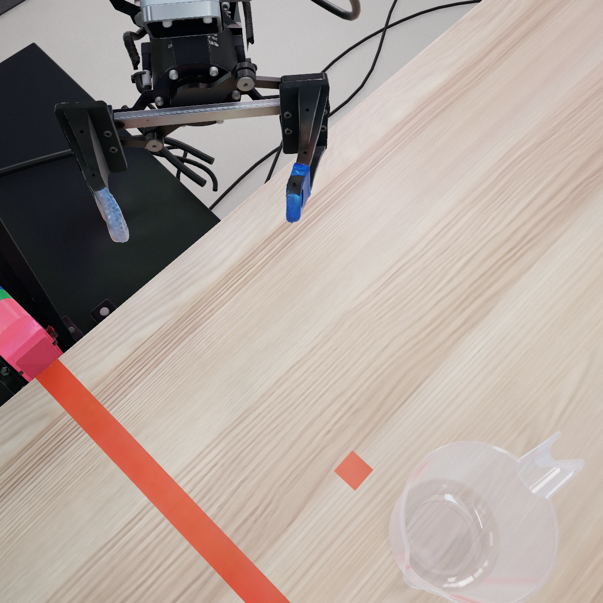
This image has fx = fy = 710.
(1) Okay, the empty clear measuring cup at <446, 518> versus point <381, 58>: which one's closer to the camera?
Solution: the empty clear measuring cup at <446, 518>
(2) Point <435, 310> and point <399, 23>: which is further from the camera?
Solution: point <399, 23>
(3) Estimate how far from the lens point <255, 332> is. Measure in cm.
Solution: 53.6 cm
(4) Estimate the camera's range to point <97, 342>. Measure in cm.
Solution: 52.5 cm
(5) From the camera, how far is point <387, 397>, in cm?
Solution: 52.4 cm
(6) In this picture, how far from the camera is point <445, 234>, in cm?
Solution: 58.0 cm
